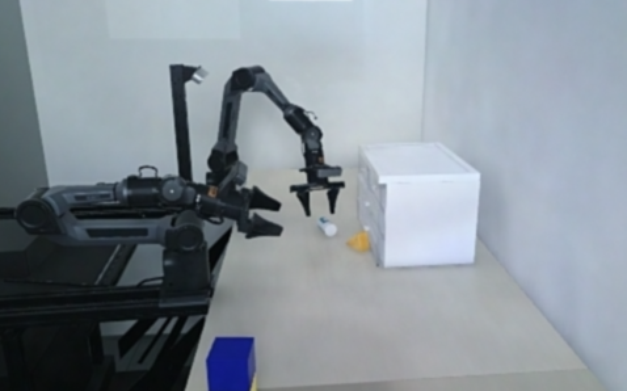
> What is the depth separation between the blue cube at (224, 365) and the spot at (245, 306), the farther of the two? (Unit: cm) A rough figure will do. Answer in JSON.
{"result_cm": 38}
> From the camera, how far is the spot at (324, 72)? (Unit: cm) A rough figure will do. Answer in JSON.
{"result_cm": 210}
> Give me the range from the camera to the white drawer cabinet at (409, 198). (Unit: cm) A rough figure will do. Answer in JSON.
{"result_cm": 128}
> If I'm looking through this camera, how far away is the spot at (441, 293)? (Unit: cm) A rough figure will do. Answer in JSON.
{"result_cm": 121}
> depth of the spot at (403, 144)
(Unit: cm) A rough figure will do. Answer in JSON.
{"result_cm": 158}
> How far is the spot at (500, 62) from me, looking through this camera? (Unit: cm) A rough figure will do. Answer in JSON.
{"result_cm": 130}
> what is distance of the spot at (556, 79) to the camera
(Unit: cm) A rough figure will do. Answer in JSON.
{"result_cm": 102}
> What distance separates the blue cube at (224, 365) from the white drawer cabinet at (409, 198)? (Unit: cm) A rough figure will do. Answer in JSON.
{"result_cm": 65}
